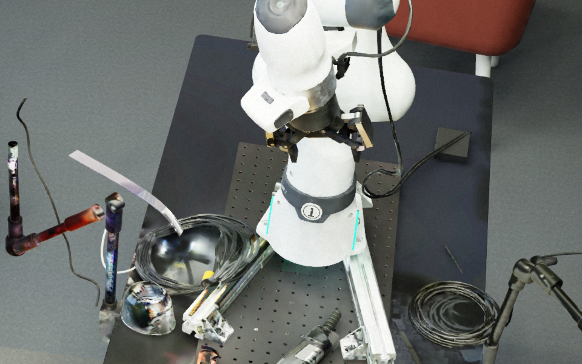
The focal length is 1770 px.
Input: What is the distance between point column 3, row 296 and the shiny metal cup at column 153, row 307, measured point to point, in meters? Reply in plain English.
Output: Straight-line distance, point column 3, row 296 to the shiny metal cup at column 153, row 307: 1.35 m.
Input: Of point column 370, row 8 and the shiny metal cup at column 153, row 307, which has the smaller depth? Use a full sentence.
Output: Point column 370, row 8 and the shiny metal cup at column 153, row 307 differ in depth, and the closer of them is point column 370, row 8.
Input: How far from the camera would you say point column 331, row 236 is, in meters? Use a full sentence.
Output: The depth of point column 331, row 236 is 2.94 m.
